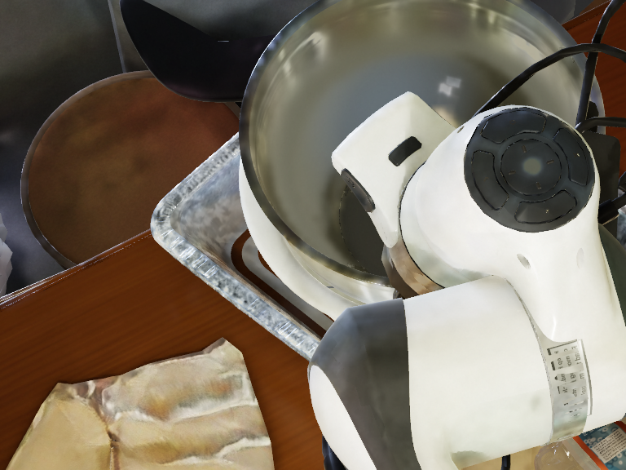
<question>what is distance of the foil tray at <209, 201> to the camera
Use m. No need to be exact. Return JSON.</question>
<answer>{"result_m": 1.6}</answer>
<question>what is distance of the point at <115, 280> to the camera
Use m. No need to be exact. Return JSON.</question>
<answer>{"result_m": 1.6}</answer>
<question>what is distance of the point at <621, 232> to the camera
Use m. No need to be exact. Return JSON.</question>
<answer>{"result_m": 1.6}</answer>
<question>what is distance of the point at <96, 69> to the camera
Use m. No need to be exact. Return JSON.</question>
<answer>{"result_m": 2.4}</answer>
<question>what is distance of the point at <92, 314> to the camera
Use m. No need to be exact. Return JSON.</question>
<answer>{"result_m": 1.6}</answer>
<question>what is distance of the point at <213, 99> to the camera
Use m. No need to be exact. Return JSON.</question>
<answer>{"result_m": 2.1}</answer>
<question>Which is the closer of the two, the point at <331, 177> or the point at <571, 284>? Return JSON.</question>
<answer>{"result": "point at <571, 284>"}</answer>
